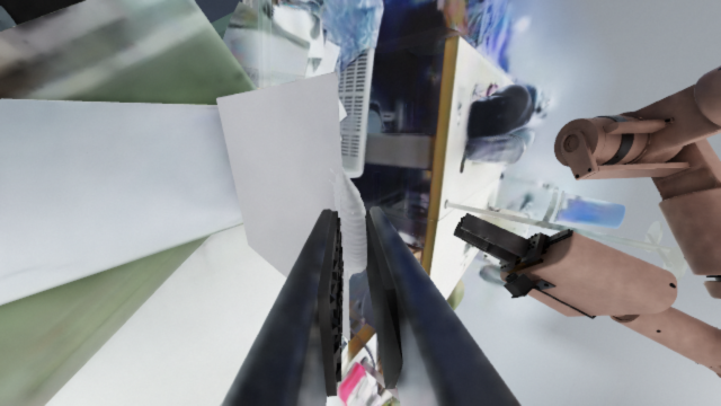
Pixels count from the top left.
The camera's distance to the surface at <311, 176> comes out to 101 millimeters.
From the lens, the surface at <198, 128> is about 198 millimeters away.
The distance from the camera to the surface at <85, 284> is 167 millimeters.
From the lens, the surface at <237, 50> is about 440 millimeters away.
The surface at <308, 94> has a depth from the camera of 84 millimeters.
The surface at <56, 109> lies at roughly 141 millimeters from the camera.
